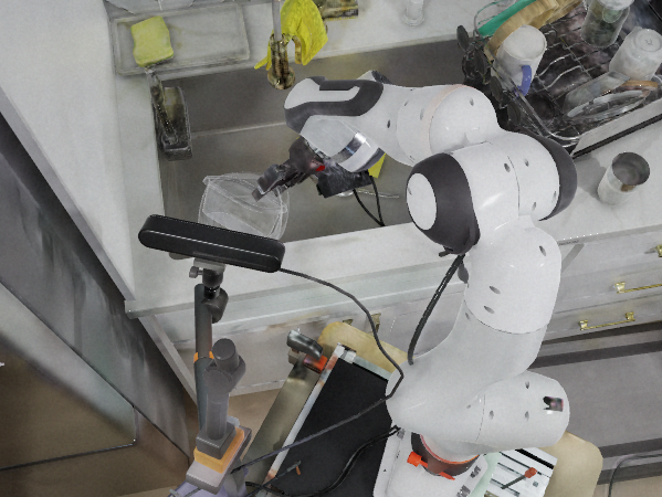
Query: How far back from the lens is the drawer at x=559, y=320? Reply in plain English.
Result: Around 6.6 ft.
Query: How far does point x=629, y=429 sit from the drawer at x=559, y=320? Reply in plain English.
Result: That's roughly 1.5 ft.
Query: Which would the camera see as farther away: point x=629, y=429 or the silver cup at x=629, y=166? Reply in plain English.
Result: That would be point x=629, y=429.
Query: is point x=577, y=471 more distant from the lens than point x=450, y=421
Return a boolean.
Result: true
